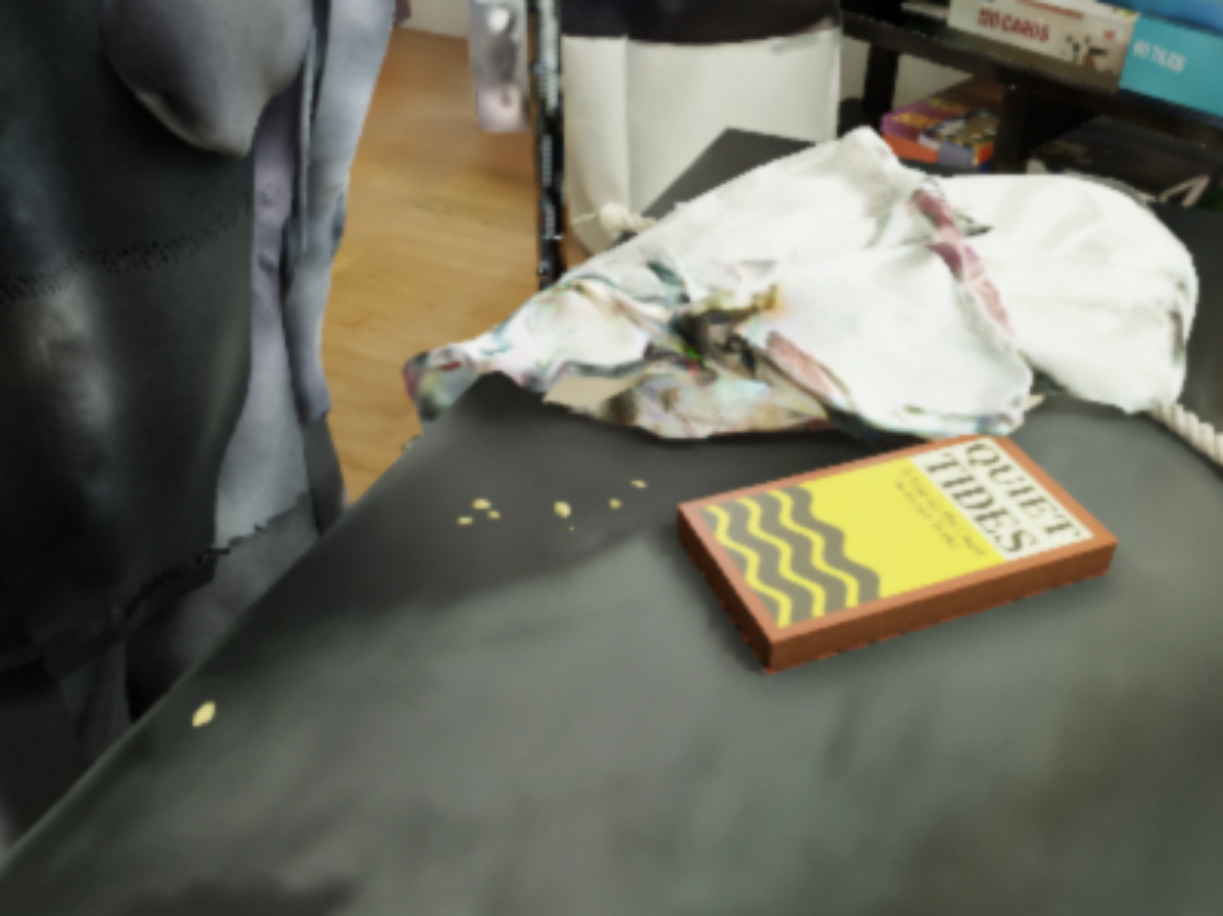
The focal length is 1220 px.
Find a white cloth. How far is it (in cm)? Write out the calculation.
Pixel: (654, 335)
Edge pixels: (561, 276), (1194, 301)
Size in the image = √((1194 - 561)² + (301 - 276)²) = 633 px
Actual size ≈ 36.0 cm
Depth = focal length · actual size / size in the image = 1220 · 36.0 / 633 = 69.4 cm
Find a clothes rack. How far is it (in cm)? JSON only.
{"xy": [550, 65], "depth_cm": 89.2}
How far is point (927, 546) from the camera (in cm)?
57.2
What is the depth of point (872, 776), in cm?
49.3
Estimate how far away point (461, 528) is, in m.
0.607
